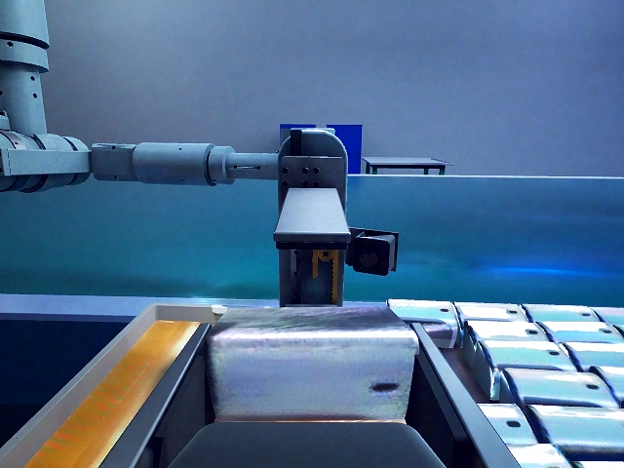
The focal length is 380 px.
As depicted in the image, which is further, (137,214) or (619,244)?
(137,214)

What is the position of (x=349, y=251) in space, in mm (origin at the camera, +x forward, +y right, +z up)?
(268, 26, -12)

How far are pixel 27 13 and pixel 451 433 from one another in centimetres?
56.7

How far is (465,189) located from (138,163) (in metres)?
1.330

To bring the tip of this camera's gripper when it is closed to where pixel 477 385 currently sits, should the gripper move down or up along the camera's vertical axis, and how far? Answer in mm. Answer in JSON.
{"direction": "down", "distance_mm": 81}

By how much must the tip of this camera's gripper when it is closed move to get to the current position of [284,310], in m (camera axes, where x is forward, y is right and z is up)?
(0.008, -0.010, 0.017)

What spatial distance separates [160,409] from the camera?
0.090m

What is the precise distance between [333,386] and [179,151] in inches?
16.14

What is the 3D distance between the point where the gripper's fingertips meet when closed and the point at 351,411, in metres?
0.022

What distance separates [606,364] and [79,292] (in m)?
0.586

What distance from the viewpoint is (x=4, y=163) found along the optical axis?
39.0 centimetres

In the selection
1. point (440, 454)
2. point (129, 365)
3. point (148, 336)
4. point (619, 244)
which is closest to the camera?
point (440, 454)

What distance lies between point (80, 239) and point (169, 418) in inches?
31.86

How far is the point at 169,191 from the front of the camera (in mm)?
1402

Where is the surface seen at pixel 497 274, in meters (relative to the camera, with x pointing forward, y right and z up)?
(0.594, 0.290, -0.063)

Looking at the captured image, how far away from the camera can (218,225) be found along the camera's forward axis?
2.928 feet

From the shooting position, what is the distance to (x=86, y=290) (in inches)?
20.61

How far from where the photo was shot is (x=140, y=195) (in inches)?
51.61

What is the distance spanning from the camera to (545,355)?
1.000 feet

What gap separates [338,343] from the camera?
114 mm

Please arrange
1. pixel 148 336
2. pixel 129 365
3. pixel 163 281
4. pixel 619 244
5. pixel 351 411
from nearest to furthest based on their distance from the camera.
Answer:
pixel 351 411, pixel 129 365, pixel 148 336, pixel 163 281, pixel 619 244

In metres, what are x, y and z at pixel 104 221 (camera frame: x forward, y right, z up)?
(0.922, -0.502, 0.030)

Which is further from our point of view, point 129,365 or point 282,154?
point 129,365

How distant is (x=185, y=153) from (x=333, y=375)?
0.404 metres

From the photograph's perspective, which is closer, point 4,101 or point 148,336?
point 148,336

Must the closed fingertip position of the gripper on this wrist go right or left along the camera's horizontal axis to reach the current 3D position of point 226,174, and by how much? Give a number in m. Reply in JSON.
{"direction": "left", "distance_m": 0.104}

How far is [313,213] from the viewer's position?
17.4 centimetres
